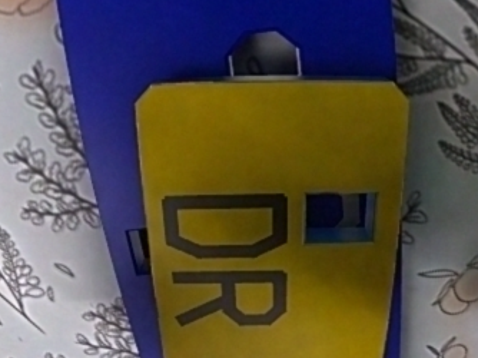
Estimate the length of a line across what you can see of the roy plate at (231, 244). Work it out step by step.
Real span ~ 4.5 cm
Edges: (157, 307), (390, 307)
Span in pixels = 390 - 157 = 233 px
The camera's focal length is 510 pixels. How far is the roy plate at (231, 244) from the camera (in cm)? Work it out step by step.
Distance = focal length * real span / span in pixels = 510 * 4.5 / 233 = 9.8 cm
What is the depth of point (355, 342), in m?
0.10
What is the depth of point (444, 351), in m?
0.12
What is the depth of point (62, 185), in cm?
10.0
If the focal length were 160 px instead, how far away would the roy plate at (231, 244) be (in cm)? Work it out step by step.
Distance = focal length * real span / span in pixels = 160 * 4.5 / 233 = 3.1 cm
